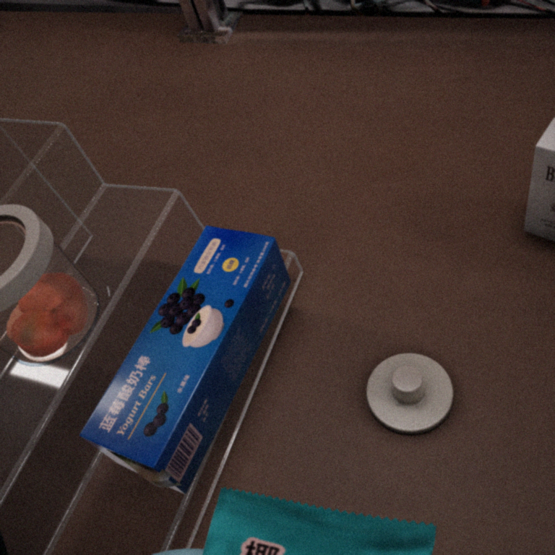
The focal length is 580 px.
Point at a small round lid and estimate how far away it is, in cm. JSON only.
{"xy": [423, 397], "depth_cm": 40.3}
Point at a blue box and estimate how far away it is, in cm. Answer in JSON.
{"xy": [227, 323], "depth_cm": 38.4}
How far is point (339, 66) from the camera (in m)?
0.659
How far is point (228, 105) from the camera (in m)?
0.669
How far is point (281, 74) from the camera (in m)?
0.677
